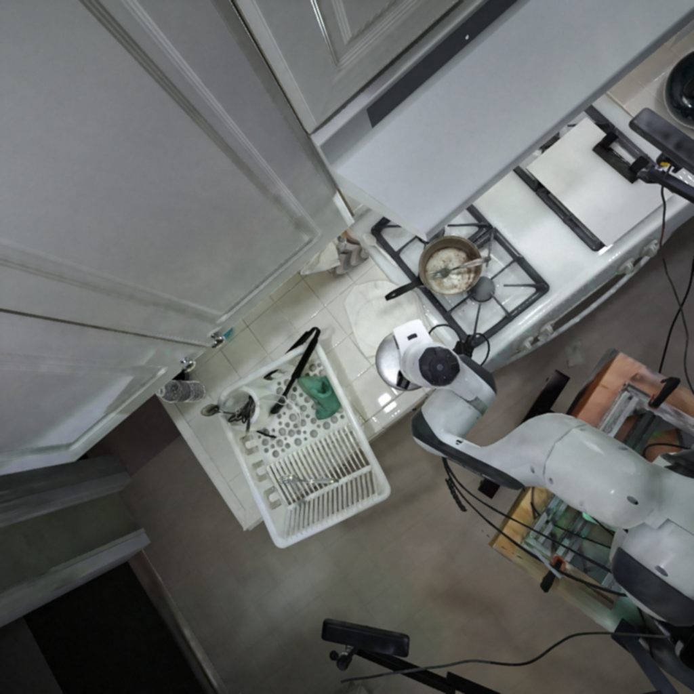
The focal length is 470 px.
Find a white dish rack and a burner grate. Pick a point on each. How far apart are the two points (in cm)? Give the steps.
White dish rack: pixel (280, 517), depth ~ 127.8 cm
Burner grate: pixel (570, 222), depth ~ 124.5 cm
Gap in the image plane ~ 110.5 cm
Depth gap = 127.8 - 124.5 = 3.3 cm
Straight-line distance = sqrt(gap in the image plane**2 + depth gap**2) = sqrt(110.5**2 + 3.3**2) = 110.5 cm
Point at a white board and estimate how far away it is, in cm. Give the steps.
Location: (576, 162)
Edges: (560, 138), (642, 218)
Apparent size = sqrt((642 - 560)**2 + (218 - 138)**2) = 115 px
Physical size ~ 29.7 cm
Distance from the camera = focal length * physical size / apparent size = 470 * 29.7 / 115 = 121.4 cm
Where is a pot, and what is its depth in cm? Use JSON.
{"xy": [462, 248], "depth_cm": 127.1}
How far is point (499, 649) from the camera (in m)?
2.02
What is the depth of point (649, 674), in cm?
98.9
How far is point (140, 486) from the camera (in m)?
2.46
